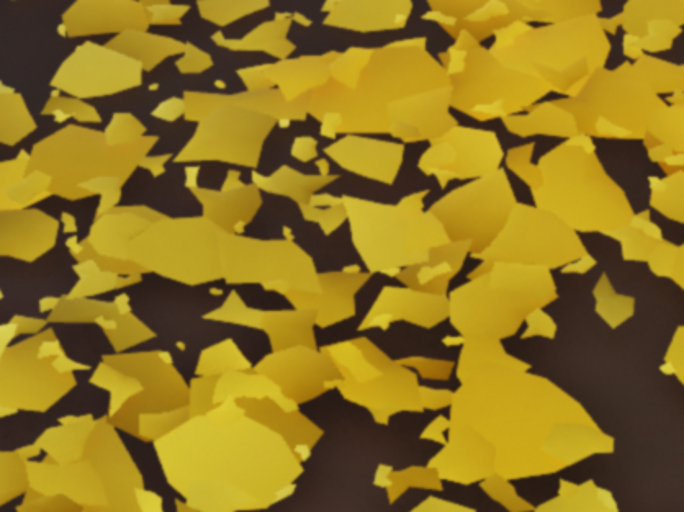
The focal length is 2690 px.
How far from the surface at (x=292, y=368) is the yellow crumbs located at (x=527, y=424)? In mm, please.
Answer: The direct distance between the yellow crumbs located at (x=527, y=424) and the surface at (x=292, y=368) works out to 24 millimetres.
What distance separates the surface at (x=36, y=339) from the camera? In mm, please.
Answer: Looking through the camera, the surface at (x=36, y=339) is about 271 millimetres away.
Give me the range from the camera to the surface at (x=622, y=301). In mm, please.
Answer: The camera sees the surface at (x=622, y=301) at a depth of 274 millimetres.
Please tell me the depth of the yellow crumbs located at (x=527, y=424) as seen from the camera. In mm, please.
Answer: The yellow crumbs located at (x=527, y=424) have a depth from the camera of 258 millimetres.
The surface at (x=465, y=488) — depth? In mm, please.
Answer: The depth at the surface at (x=465, y=488) is 259 millimetres.
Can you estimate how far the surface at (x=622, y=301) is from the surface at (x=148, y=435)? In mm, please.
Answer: Between the surface at (x=148, y=435) and the surface at (x=622, y=301), the distance is 51 millimetres.
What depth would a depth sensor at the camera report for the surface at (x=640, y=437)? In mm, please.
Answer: Measured from the camera, the surface at (x=640, y=437) is 263 millimetres away.
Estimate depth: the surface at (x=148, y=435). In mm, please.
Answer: The distance between the lens and the surface at (x=148, y=435) is 258 millimetres.
